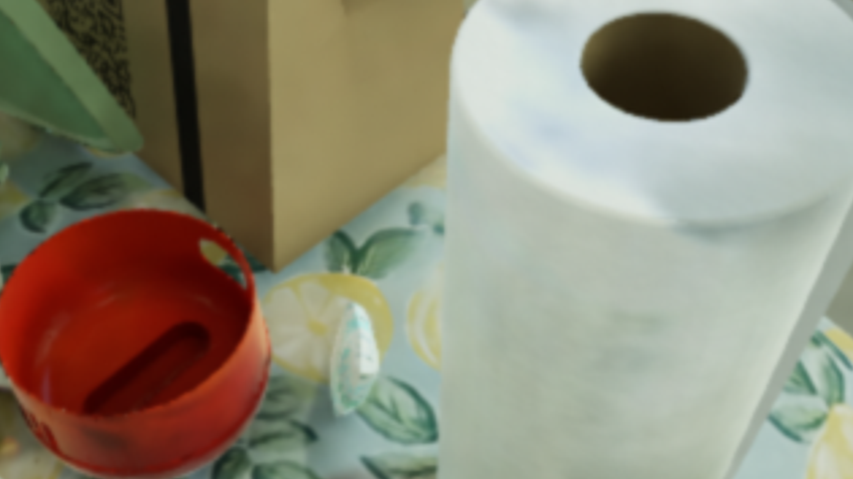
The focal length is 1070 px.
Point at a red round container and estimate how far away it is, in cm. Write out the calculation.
Location: (96, 391)
Edges: (95, 216), (174, 478)
Size in pixels = sqrt((174 - 95)^2 + (478 - 216)^2) = 274 px
Real size ≈ 13.4 cm
Distance from the camera = focal length * real size / size in pixels = 1070 * 13.4 / 274 = 52.3 cm
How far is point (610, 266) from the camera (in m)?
0.244
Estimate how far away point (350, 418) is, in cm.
52.4
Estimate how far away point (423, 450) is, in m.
0.510
